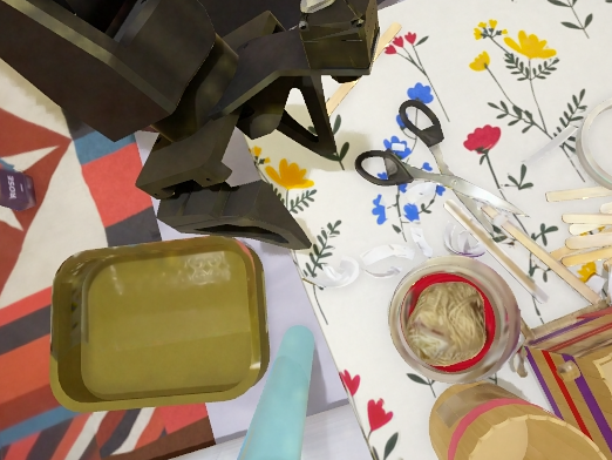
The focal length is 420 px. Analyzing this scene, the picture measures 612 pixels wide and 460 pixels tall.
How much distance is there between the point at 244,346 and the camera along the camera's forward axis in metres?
0.53

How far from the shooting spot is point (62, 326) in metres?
0.51

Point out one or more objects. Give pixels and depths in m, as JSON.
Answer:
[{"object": "olive plastic basket", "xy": [203, 337], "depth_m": 0.535}, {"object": "curled white strip", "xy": [351, 270], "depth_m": 0.338}]

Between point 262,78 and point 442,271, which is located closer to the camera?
point 262,78

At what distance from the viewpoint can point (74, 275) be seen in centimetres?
54.2

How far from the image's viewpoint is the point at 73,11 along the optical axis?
15.4 cm

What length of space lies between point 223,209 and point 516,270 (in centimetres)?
23.8

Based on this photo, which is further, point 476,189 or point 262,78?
point 476,189

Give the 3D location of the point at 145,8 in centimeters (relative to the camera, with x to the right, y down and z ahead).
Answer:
(-6.3, -8.7, 16.9)

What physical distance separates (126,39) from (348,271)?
0.23 meters

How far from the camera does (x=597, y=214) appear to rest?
32.2 centimetres

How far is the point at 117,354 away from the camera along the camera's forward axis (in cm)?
54.5

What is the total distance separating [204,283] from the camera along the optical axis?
0.55 m

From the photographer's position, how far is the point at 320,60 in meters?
0.17

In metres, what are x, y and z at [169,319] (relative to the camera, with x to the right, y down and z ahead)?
(-0.174, 0.115, 0.545)

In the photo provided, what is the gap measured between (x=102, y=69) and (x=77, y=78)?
0.053ft

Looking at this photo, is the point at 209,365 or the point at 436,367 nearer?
the point at 436,367

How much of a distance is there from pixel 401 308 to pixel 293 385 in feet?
0.35
